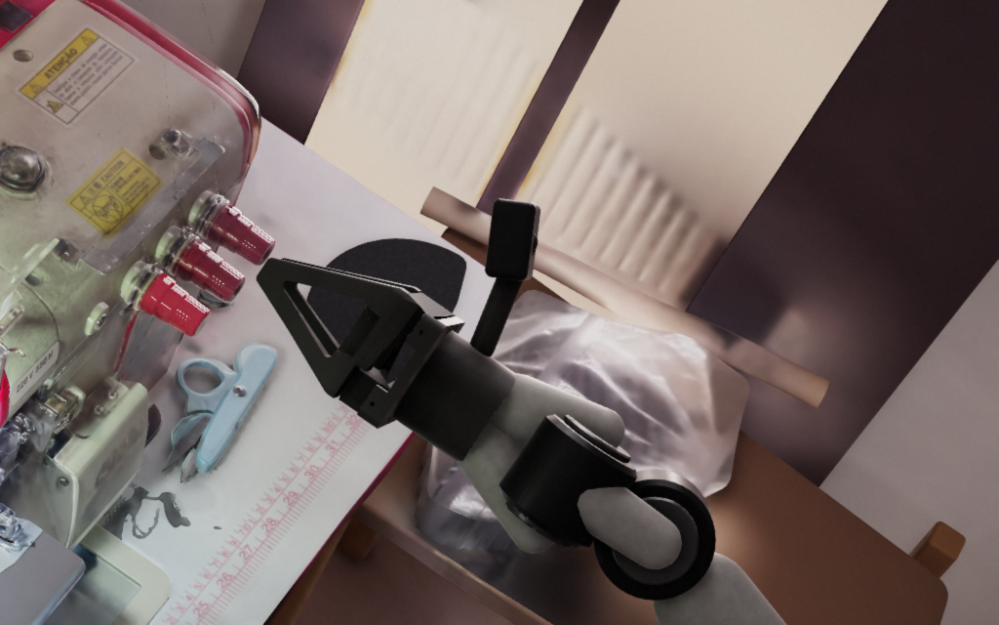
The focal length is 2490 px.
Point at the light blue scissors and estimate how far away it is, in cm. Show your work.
Location: (256, 368)
Edge pixels: (176, 385), (240, 424)
Size in the image = √((240 − 176)² + (424 − 385)²) = 75 px
Real size ≈ 4.8 cm
Distance from the camera = focal length × real size ÷ size in the image = 2490 × 4.8 ÷ 75 = 159.4 cm
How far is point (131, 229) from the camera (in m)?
1.278
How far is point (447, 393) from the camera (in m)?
1.316
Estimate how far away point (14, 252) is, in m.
1.256
